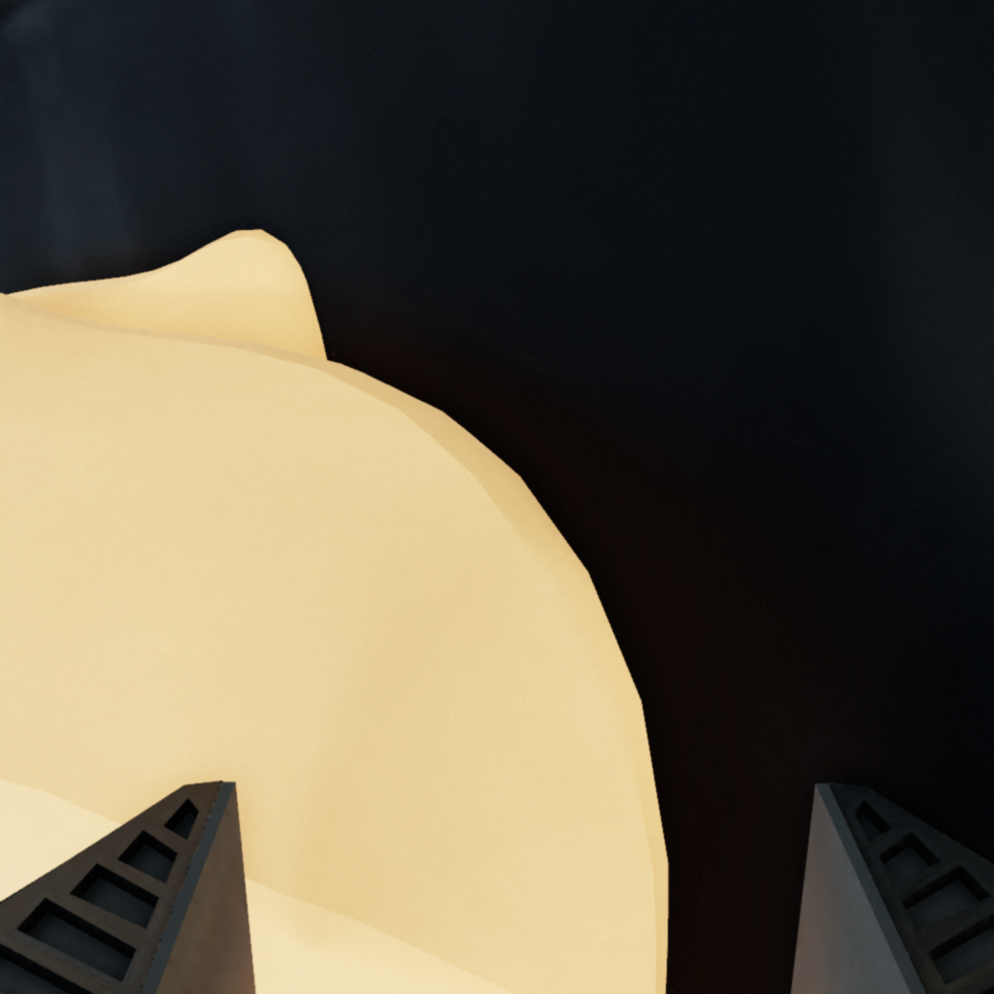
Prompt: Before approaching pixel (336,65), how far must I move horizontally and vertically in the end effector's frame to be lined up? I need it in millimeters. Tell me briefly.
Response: The gripper should go 21 mm left and 71 mm up.

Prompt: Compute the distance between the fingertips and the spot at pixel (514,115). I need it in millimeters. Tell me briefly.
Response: I estimate 76 mm.

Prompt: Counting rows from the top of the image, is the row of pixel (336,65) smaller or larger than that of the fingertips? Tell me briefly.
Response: The row number is smaller for pixel (336,65).

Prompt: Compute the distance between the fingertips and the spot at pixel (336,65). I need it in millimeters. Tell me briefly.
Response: I estimate 93 mm.

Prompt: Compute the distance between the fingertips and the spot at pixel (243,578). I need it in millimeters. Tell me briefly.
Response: I estimate 43 mm.

